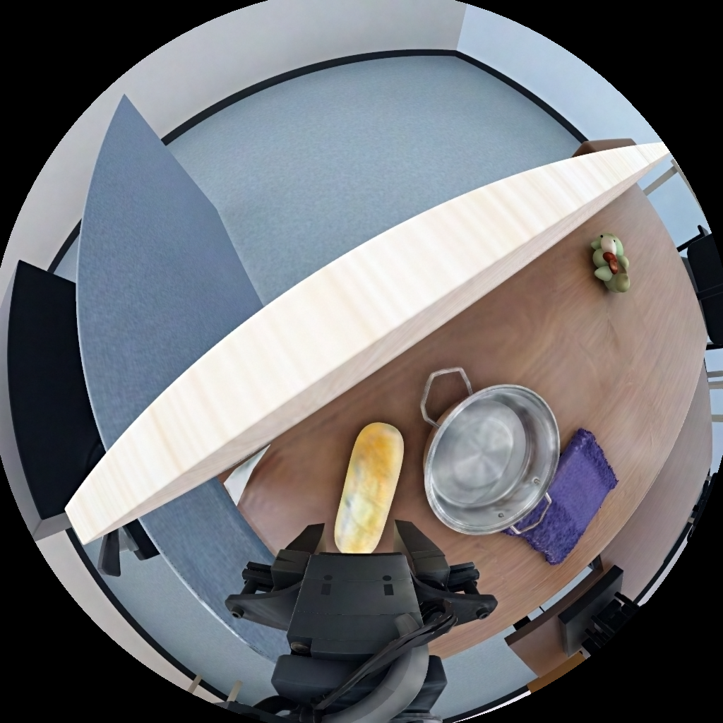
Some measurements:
Give the depth of the bread at x=363, y=529 relative to the camera. Answer in a sentence.
The bread at x=363, y=529 sits about 14.1 cm away.

nearer the camera? the surface at x=492, y=261 or the surface at x=584, y=311
Tell me briefly.
the surface at x=492, y=261

What's the range from the camera to the surface at x=311, y=136? Tell me briefly.
Roughly 103.2 cm from the viewpoint.

depth from camera for the light green toy at x=613, y=263
Tell me briefly.
Maybe 15.0 cm.

In this picture, how far from the camera is the metal pot at x=468, y=451? Tell me briefly.
Depth: 16.7 cm.

Give me the difference in range between the surface at x=280, y=177 and the surface at x=369, y=556, the first being farther. Tell me briefly.
94.2 cm more distance.

From the camera, how far is the surface at x=259, y=256? Tell me briefly.
Around 95.8 cm.

is the camera less than 14 cm away from the surface at x=587, y=222
(yes/no)
no

